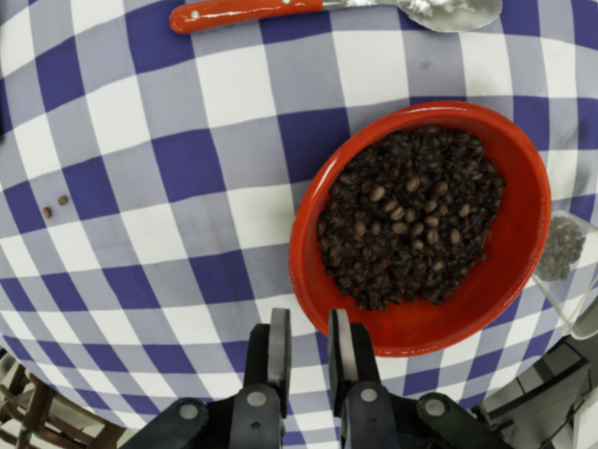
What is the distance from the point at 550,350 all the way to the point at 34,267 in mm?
1365

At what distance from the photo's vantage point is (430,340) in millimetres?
196

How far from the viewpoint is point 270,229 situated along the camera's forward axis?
212 mm

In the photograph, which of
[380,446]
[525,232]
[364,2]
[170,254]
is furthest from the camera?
[170,254]

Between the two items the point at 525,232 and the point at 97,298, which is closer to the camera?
the point at 525,232

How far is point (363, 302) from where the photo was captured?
20.6cm

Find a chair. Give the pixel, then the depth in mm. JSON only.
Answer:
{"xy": [15, 425], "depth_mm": 770}

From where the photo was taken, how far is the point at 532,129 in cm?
18.3

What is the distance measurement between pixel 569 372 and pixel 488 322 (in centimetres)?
37.2

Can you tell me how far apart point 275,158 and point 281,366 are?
132mm

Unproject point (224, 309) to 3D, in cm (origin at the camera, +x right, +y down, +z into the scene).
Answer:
(-5.9, 6.7, 24.1)

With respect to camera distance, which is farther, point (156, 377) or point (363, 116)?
point (156, 377)

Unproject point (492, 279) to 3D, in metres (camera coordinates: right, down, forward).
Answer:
(0.137, 0.039, 0.194)

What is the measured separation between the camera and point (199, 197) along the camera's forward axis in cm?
20.1

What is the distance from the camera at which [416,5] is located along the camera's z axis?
0.491 ft

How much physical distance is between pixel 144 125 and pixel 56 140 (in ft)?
0.253

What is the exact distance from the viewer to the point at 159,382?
286 mm

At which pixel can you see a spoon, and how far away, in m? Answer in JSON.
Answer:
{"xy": [416, 3], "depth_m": 0.149}

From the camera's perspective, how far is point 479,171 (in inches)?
6.97
